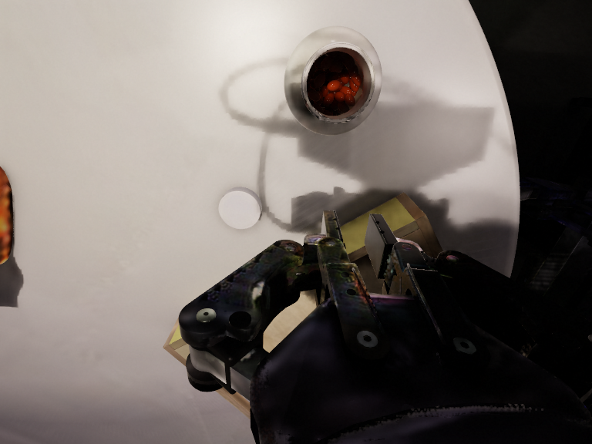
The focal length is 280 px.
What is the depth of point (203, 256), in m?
0.296
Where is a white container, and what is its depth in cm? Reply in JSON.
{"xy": [304, 79], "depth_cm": 13.5}
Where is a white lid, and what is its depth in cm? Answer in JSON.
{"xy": [237, 207], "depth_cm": 25.9}
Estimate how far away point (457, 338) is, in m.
0.075
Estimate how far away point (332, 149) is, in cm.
24.5
